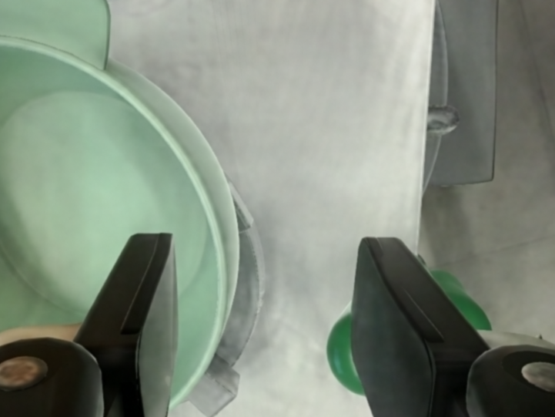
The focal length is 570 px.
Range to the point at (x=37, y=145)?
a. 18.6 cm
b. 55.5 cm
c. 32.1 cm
a
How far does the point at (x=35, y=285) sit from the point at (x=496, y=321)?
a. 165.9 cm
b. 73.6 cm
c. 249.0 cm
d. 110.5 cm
d
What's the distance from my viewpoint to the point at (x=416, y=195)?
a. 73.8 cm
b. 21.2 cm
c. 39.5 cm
b
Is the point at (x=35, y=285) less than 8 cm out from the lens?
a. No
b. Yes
a
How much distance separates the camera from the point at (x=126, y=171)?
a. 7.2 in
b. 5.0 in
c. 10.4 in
a
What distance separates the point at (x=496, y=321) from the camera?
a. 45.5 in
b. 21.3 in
a
